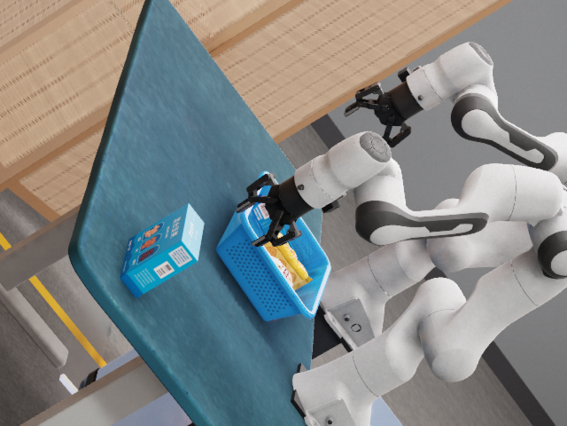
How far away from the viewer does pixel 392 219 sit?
3920 mm

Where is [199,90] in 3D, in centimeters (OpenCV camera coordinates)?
(-19.4, -28.4, 484.2)

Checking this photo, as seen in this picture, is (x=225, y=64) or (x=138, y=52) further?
(x=225, y=64)

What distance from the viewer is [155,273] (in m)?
3.841

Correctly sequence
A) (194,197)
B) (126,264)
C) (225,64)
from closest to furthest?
1. (126,264)
2. (194,197)
3. (225,64)

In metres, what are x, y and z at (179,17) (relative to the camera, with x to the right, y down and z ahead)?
(-0.248, -0.466, 4.996)

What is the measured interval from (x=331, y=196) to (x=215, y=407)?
1.489 ft

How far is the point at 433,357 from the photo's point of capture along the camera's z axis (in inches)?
165.20

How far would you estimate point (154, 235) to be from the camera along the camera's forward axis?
154.10 inches

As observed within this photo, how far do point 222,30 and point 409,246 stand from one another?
79.0 centimetres

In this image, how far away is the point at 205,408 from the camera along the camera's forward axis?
388.6 cm

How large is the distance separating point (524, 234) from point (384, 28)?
805 millimetres

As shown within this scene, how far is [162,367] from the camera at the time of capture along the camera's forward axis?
382.5 cm

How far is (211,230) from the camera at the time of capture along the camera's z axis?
4.416 meters

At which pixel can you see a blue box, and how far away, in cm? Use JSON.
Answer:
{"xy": [168, 233], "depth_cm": 387.6}

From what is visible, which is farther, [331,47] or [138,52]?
[331,47]

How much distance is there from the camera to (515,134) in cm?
453.3

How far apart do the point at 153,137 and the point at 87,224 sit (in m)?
0.592
